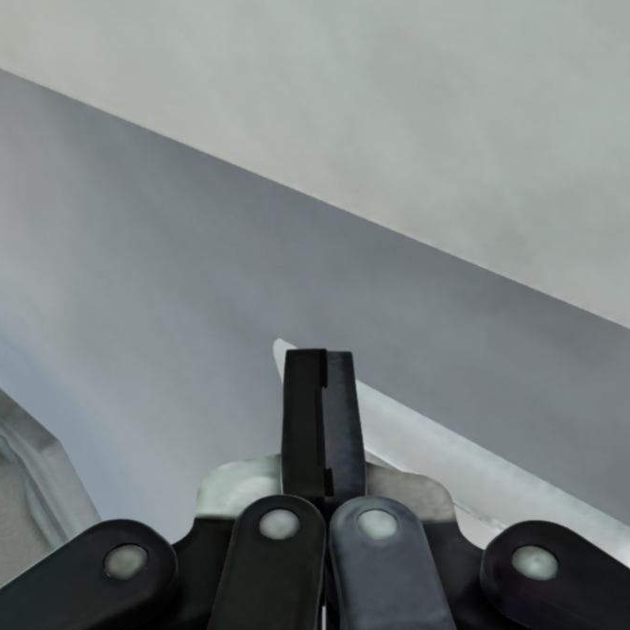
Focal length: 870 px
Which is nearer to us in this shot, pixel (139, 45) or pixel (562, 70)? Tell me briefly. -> That's pixel (562, 70).
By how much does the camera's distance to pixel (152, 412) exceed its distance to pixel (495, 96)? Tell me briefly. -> Depth difference is 314 mm.
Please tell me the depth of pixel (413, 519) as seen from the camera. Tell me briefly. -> Roughly 111 mm from the viewpoint.
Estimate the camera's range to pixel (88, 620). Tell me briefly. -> Estimated at 97 mm.
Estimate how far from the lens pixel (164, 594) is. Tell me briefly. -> Around 103 mm.
